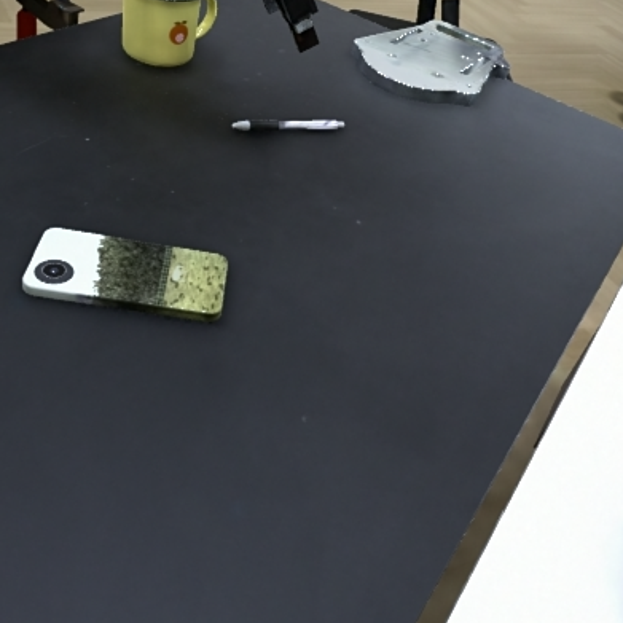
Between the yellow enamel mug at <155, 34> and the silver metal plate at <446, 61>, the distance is seventeen inches.
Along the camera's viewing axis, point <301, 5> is twenty-six inches out.
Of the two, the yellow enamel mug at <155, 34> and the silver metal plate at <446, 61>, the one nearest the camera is the yellow enamel mug.
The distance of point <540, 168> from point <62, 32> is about twenty-four inches.
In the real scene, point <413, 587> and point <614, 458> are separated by nine inches, point to point.
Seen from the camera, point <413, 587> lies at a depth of seventeen inches.
